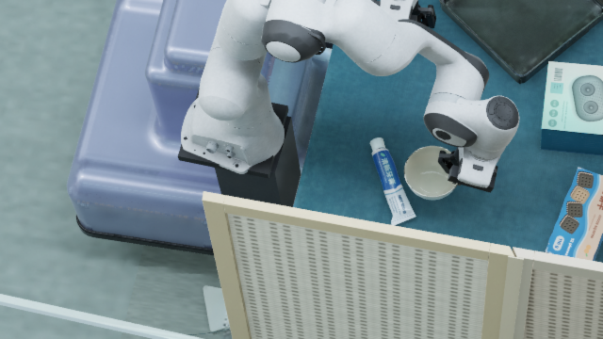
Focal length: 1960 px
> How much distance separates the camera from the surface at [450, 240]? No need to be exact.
10 ft
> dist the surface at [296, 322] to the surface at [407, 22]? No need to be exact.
2 ft
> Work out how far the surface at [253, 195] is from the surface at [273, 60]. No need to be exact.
1 ft
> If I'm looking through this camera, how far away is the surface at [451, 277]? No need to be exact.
10 ft
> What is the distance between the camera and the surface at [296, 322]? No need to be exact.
12 ft
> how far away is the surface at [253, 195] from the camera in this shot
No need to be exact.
14 ft
